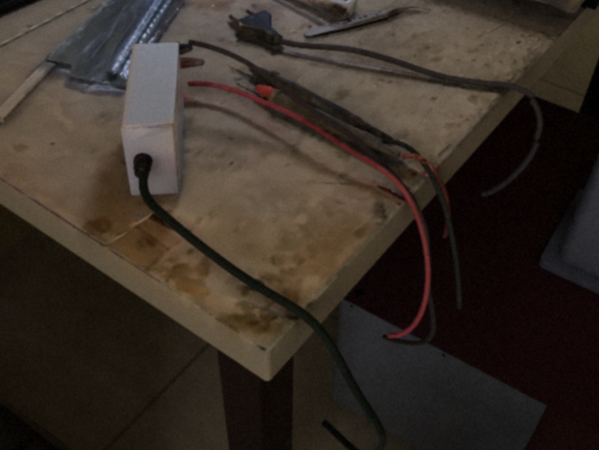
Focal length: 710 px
Q1. How far from the camera would you say the white power supply box at pixel <147, 77> is?
[A] 48 centimetres [B] 19 centimetres [C] 30 centimetres
A1. [A]

Q2. what depth is the power supply cable at pixel <156, 208> at
[A] 43 centimetres [B] 93 centimetres [C] 201 centimetres
A2. [A]

Q3. Tell me the distance from the viewpoint to the dark grey power plug at pixel <263, 28>.
[A] 61 centimetres [B] 127 centimetres
A3. [A]

Q4. Between the spot at pixel <16, 116> and the spot at pixel <308, 441>, which is further from where the shot was taken?
[A] the spot at pixel <308, 441> [B] the spot at pixel <16, 116>
A4. [A]

Q5. Which object lies further away from the lens, the spot at pixel <432, 341> or the spot at pixel <231, 183>?
[A] the spot at pixel <432, 341> [B] the spot at pixel <231, 183>
A5. [A]

Q6. How far off is the spot at pixel <252, 323> from whoever took this picture?
[A] 41 centimetres [B] 85 centimetres [C] 175 centimetres
A6. [A]

Q7. Estimate how far from the lens the spot at pixel <443, 332> is.
[A] 89 centimetres [B] 411 centimetres [C] 247 centimetres [D] 148 centimetres
A7. [A]

Q8. From the camera's point of view, is the spot at pixel <47, 442> more than 30 centimetres away?
[A] Yes [B] No
A8. [A]

